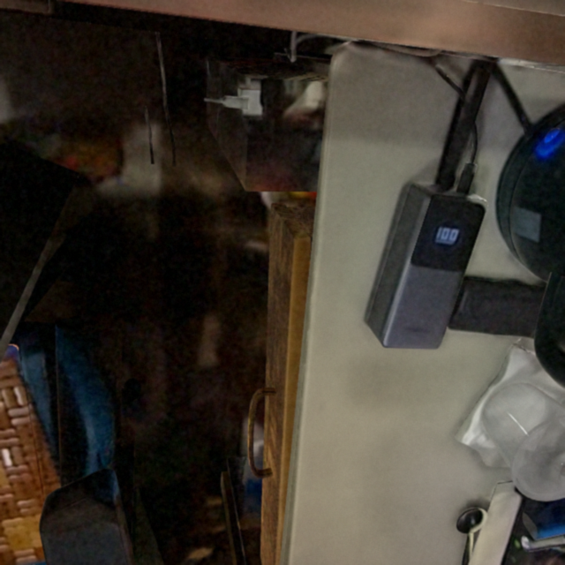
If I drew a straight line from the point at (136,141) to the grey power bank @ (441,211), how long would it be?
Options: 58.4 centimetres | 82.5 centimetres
82.5 centimetres

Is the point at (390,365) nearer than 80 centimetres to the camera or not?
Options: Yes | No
Yes

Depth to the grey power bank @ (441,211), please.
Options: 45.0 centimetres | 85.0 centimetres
45.0 centimetres

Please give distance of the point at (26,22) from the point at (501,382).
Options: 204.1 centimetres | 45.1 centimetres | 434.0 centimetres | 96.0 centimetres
96.0 centimetres

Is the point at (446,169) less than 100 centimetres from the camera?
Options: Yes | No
Yes

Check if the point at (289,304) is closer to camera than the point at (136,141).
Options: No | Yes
Yes

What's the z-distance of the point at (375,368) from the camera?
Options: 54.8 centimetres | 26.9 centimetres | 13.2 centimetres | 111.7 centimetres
54.8 centimetres

